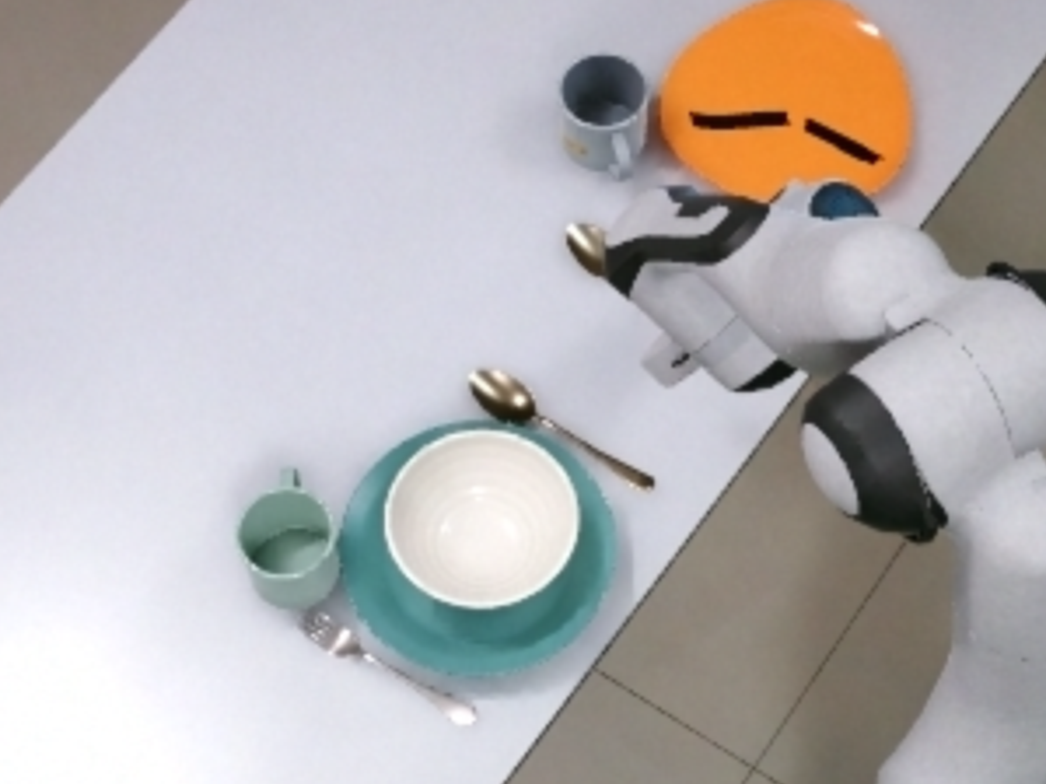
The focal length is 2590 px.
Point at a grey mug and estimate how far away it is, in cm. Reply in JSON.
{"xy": [596, 110], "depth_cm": 251.7}
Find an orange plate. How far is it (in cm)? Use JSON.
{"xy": [802, 99], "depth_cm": 251.1}
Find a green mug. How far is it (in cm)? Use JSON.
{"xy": [285, 523], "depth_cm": 232.8}
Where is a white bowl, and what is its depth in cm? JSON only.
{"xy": [495, 491], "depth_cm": 232.3}
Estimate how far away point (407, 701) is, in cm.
227.1
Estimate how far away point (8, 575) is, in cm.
233.3
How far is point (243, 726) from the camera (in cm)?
226.6
